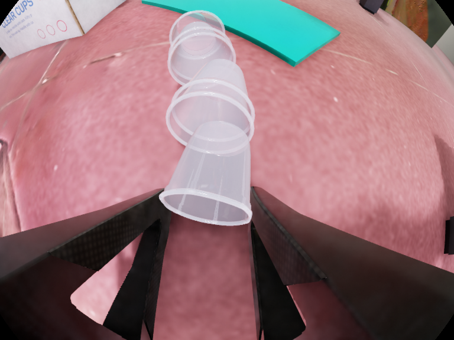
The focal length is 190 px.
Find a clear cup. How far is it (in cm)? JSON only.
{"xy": [219, 194], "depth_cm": 5.7}
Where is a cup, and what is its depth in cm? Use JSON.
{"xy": [223, 75], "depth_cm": 7.6}
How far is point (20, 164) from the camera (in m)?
0.091
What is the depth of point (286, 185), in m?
0.099
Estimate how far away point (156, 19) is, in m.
0.149
